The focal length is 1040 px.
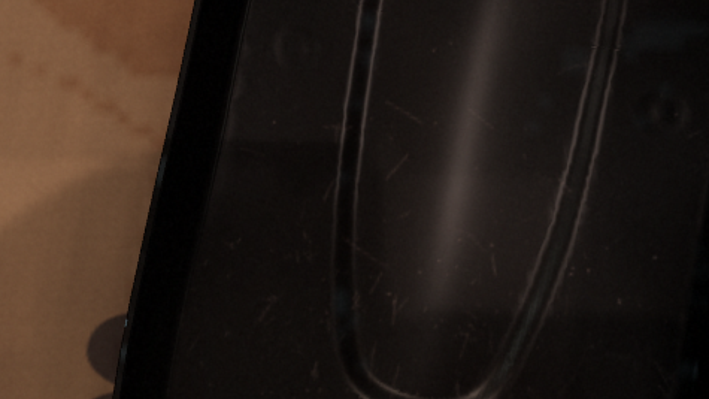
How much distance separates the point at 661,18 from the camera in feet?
0.939

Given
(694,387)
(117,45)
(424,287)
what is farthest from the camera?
(117,45)

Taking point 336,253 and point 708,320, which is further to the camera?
point 336,253

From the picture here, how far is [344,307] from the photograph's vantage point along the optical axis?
27.0 centimetres

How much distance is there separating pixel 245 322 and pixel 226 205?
0.101ft

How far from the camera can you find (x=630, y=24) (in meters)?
0.288

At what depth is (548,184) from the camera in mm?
277

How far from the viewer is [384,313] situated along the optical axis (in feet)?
0.885

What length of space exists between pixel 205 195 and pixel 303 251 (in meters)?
0.030

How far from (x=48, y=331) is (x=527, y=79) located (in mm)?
147

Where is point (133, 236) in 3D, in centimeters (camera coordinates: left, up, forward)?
(6.1, -1.0, 28.5)

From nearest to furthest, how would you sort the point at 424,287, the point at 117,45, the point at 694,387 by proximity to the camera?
1. the point at 694,387
2. the point at 424,287
3. the point at 117,45

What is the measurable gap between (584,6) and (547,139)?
0.133 ft

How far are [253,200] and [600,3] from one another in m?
0.111

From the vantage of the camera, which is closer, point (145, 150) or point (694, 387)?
point (694, 387)

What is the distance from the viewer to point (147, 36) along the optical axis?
11.81 inches

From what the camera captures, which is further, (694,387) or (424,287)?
(424,287)

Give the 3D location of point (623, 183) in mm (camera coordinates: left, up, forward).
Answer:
(-71, 4, 275)

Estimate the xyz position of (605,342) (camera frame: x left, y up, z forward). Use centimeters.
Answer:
(-6.3, -3.6, 26.2)

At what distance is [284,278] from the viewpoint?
27.0 centimetres

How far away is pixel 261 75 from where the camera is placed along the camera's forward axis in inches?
11.11

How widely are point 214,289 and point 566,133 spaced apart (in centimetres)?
10.2

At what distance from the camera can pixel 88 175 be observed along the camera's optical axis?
0.951ft
